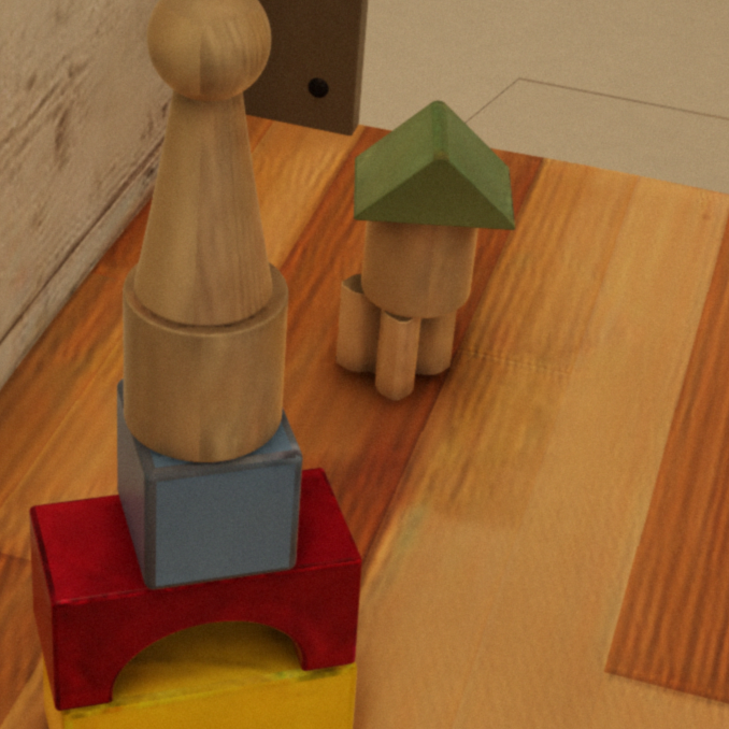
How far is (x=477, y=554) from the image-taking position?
466 millimetres

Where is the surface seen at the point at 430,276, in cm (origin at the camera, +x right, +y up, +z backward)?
(1.7, 2.2, -48.9)

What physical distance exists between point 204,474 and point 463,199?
0.15 m

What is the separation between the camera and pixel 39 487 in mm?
474

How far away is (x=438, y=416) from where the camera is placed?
50.8 cm

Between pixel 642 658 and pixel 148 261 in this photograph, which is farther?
pixel 642 658

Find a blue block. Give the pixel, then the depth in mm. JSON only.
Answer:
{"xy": [187, 501], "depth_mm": 353}

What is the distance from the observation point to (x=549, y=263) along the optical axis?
22.45 inches

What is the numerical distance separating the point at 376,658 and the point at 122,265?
0.17 metres

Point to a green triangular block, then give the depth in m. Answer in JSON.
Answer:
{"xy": [449, 180], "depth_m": 0.470}

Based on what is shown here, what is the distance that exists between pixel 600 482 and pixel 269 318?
0.17 metres

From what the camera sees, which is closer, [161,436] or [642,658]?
[161,436]

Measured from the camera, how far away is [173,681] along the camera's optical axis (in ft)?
1.27

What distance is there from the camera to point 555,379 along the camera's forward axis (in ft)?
1.72

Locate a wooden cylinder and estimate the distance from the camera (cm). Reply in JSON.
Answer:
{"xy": [169, 365], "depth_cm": 33.8}

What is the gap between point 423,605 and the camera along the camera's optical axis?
450mm

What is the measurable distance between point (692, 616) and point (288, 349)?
13.7 centimetres

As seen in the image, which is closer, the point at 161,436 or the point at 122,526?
the point at 161,436

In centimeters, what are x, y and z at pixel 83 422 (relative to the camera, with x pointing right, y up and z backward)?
(-7.2, -1.5, -49.6)

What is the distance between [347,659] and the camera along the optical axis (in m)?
0.39
